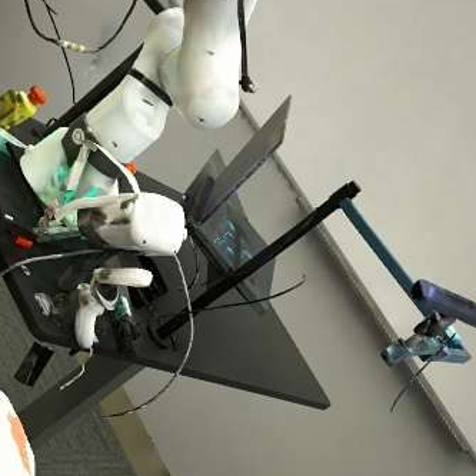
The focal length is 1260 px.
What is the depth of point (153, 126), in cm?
213.6
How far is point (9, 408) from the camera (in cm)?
161.4
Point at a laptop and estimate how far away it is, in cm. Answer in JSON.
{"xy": [227, 238], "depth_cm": 238.2}
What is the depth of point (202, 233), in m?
2.269
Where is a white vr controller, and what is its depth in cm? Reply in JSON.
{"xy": [100, 295], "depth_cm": 197.4}
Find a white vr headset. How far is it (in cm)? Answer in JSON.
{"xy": [132, 232], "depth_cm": 195.7}
